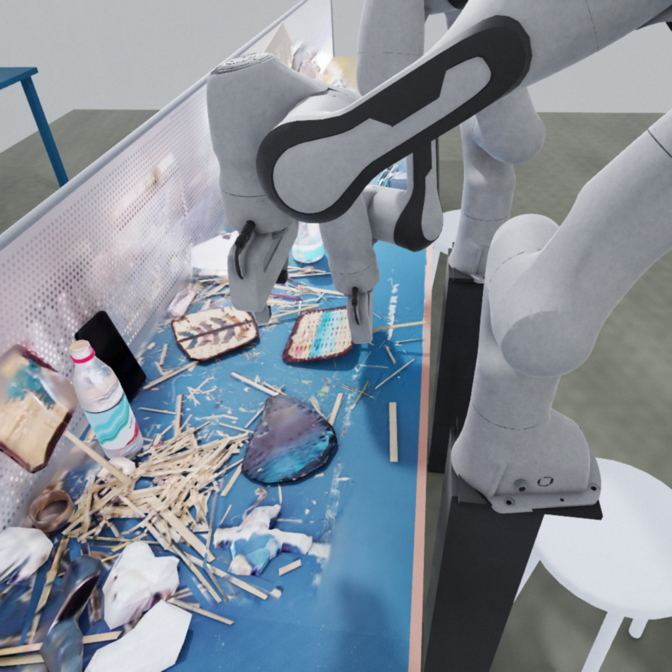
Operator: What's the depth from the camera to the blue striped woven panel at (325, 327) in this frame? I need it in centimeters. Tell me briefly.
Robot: Around 113.1 centimeters.
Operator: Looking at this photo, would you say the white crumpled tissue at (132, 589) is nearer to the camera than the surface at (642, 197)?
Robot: No
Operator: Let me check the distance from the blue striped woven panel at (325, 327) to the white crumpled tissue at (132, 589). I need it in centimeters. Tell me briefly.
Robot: ~59.7 centimeters
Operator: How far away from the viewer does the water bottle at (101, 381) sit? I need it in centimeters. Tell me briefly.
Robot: I'd say 80.6 centimeters.
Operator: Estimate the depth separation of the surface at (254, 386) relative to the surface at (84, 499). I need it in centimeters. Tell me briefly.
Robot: The surface at (254, 386) is 18.1 centimeters farther back.
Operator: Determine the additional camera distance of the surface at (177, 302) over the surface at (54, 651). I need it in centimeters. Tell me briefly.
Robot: I'd say 57.5 centimeters.
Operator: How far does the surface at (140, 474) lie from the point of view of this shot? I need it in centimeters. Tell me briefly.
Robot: It's about 87.6 centimeters away.
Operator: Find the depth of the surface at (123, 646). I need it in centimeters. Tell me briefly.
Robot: That's 66.3 centimeters.
